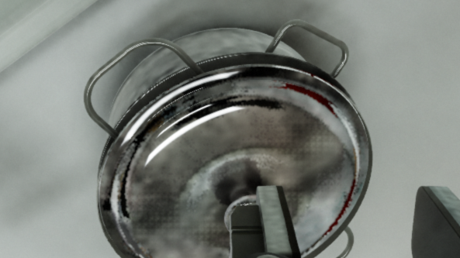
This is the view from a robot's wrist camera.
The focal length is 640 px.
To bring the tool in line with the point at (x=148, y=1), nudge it left.
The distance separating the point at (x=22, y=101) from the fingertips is 13.4 centimeters.
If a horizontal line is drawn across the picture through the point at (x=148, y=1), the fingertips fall below it.
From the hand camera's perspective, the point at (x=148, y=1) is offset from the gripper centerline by 4.6 centimeters up.
